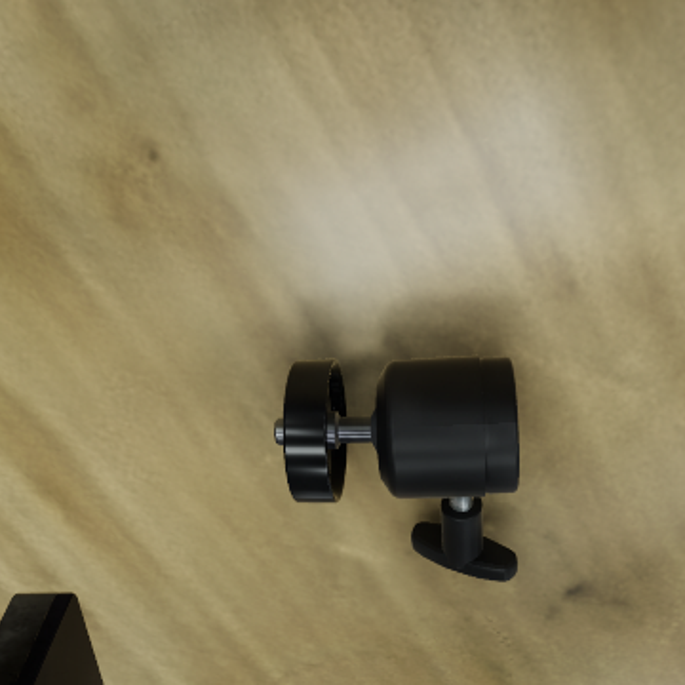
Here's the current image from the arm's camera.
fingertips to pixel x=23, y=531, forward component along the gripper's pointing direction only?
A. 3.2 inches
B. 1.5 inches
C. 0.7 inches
A. 3.2 inches
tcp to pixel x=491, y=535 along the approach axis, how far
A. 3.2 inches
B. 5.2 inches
A. 3.2 inches
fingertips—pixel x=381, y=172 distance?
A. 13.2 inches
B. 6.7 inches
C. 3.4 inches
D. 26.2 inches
C. 3.4 inches
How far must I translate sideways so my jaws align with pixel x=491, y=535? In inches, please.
right by 0.6 inches
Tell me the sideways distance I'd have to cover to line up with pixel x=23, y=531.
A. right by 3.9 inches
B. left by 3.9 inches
B. left by 3.9 inches
